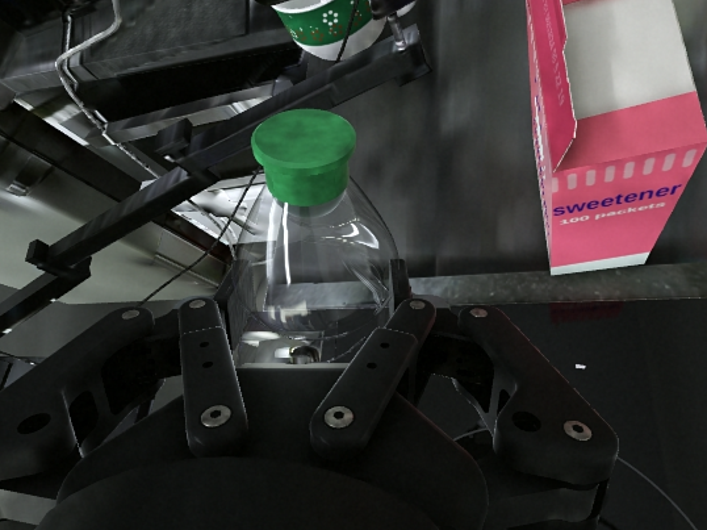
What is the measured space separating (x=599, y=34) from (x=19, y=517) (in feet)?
0.927

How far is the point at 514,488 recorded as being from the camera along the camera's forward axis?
9.2 centimetres

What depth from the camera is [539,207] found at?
1.157ft

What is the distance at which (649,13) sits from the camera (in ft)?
0.688

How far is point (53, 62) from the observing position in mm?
773

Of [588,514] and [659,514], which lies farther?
[659,514]

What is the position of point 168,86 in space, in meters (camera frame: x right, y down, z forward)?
(-0.313, -0.304, 0.745)

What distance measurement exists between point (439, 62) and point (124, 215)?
0.351m

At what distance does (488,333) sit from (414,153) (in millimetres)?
318

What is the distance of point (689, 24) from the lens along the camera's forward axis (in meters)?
0.358

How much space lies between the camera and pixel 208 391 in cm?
10.0

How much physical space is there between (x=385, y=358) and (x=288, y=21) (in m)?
0.431

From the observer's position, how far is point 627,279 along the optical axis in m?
0.310

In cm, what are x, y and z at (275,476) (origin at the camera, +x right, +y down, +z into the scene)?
(-1.0, 2.6, 5.6)

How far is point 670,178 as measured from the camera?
0.204 meters

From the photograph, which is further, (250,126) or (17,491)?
(250,126)

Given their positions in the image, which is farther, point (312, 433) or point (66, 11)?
point (66, 11)
